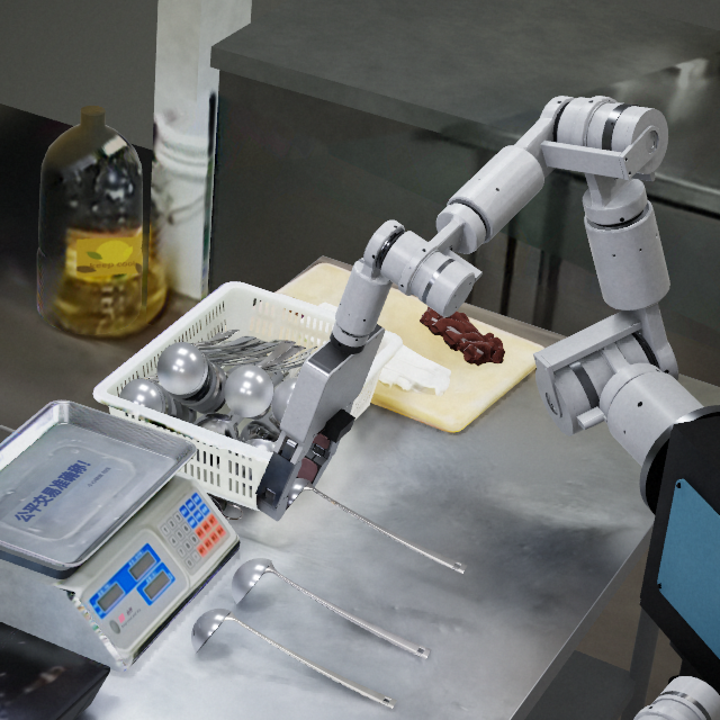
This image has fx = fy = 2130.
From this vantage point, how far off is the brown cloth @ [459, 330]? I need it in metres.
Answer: about 3.5m
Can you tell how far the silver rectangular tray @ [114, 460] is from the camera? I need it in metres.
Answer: about 2.9m
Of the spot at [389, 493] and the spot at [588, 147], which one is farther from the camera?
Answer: the spot at [389, 493]
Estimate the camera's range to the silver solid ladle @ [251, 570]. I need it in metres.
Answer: about 2.8m
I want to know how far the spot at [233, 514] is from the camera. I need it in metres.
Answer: about 3.1m
